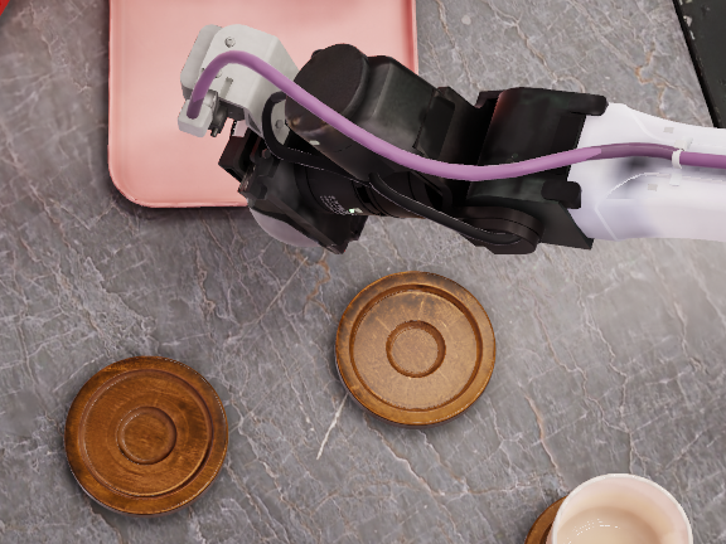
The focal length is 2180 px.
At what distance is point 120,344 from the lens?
1495mm

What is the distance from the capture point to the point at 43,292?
1.51 m

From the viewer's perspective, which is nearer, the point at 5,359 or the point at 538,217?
the point at 538,217

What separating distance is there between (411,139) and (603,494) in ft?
1.17

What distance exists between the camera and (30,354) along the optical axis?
1.49 m

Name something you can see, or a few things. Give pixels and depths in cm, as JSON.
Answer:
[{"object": "brown coaster", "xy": [421, 364], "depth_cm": 149.0}]

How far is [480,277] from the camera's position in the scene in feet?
4.98

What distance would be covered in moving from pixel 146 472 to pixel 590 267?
34.0 centimetres

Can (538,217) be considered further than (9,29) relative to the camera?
No

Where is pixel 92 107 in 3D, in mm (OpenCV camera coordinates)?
(-193, -117, 1551)

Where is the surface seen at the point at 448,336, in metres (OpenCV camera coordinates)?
(0.058, 0.045, 1.493)

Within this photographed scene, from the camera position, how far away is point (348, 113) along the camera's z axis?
1.15 meters

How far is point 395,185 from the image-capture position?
1211 mm

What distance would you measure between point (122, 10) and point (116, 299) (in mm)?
218

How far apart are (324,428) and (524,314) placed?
0.530 feet

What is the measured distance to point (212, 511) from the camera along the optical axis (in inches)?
57.44

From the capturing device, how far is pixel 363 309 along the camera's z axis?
1.50 metres

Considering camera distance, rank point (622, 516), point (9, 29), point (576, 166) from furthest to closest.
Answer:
point (9, 29) > point (622, 516) > point (576, 166)
